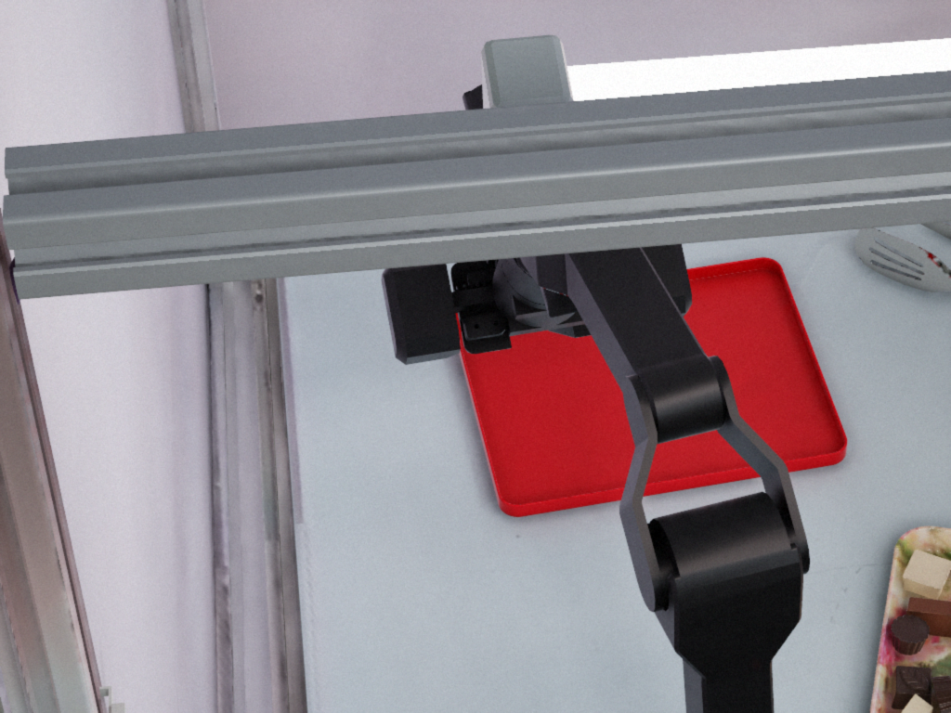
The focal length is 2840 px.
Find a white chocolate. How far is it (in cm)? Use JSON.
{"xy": [926, 572], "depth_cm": 189.2}
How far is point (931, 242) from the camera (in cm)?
213.5
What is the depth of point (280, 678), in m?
1.89
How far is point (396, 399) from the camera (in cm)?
204.0
